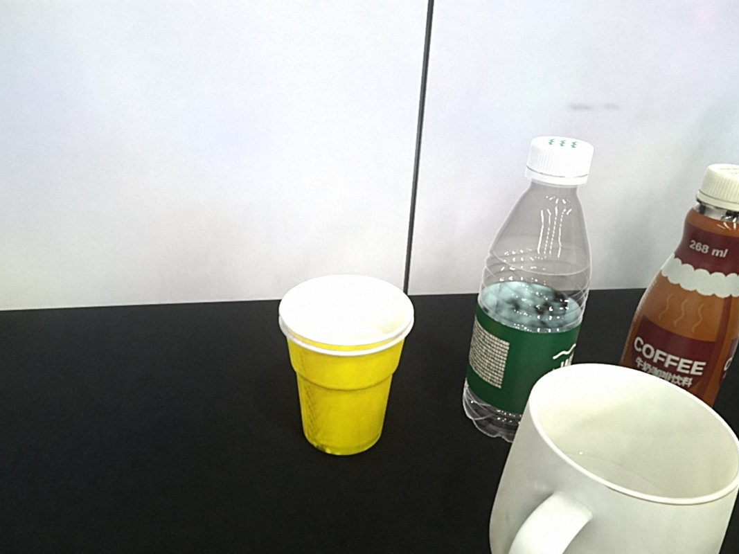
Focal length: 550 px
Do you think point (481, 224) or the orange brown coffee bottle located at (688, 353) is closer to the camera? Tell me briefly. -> The orange brown coffee bottle located at (688, 353), it seems.
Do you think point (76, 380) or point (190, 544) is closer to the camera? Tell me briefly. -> Point (190, 544), it seems.
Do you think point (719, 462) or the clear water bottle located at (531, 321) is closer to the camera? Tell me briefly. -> Point (719, 462), it seems.
